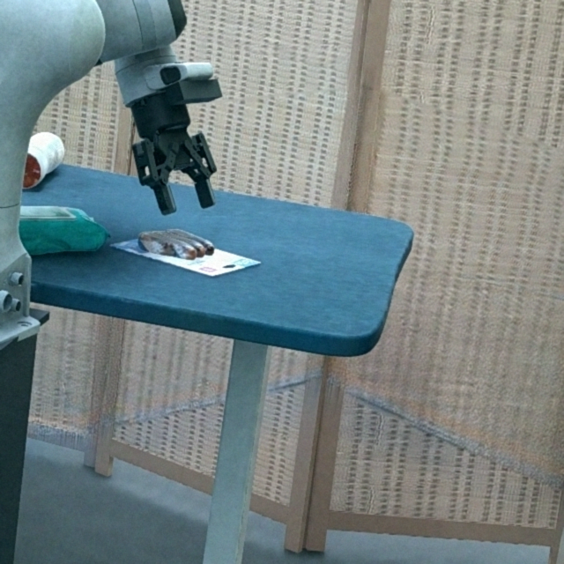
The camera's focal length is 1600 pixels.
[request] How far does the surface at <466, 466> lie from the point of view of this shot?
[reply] 312 centimetres
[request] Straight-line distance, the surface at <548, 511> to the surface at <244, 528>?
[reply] 94 centimetres
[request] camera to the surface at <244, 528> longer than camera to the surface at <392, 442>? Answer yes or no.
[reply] no
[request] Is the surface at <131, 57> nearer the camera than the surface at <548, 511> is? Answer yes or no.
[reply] yes
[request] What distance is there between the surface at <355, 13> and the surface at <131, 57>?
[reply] 80 centimetres
